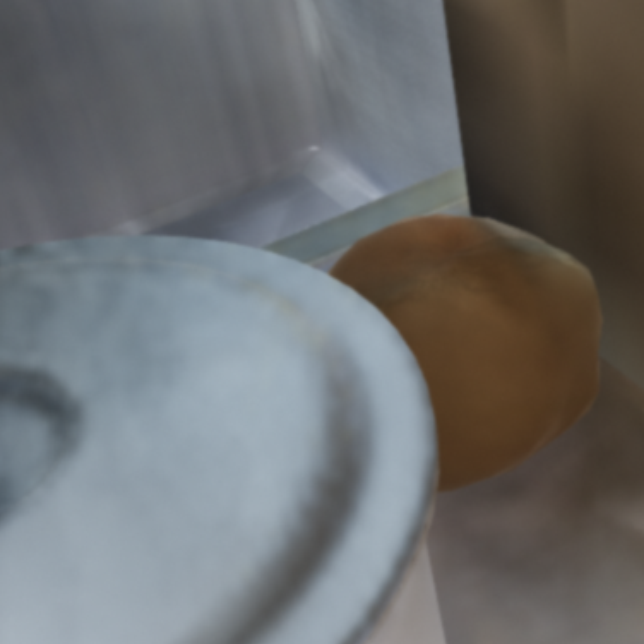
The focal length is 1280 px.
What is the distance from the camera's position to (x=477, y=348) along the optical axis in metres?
0.315

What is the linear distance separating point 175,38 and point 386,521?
81.7cm

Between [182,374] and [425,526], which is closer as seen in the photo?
[425,526]

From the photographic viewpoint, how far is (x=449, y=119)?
0.820 meters

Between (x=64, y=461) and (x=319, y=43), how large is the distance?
0.790m

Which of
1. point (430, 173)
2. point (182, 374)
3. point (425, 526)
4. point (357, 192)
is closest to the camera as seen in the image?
point (425, 526)

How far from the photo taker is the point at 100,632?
0.620 feet

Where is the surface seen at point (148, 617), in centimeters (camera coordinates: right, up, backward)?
(-2.6, -4.4, -19.0)

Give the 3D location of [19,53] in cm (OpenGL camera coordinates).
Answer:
(-20.9, 18.5, -93.4)

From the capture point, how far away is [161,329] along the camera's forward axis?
25.4cm

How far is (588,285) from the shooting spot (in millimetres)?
339

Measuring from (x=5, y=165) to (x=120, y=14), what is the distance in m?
0.136

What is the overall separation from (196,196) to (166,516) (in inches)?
32.96

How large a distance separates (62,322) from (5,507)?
52 millimetres

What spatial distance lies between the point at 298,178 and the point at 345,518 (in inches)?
32.68

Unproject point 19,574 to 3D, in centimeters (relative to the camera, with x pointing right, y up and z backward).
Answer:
(-4.7, -3.9, -20.1)

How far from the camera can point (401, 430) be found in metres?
0.224

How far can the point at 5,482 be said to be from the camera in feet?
0.741

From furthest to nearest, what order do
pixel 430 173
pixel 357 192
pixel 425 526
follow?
1. pixel 357 192
2. pixel 430 173
3. pixel 425 526

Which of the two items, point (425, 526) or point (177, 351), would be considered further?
point (177, 351)

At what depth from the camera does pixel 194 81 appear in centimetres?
99.7

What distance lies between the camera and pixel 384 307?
1.054ft

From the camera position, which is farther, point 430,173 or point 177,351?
point 430,173
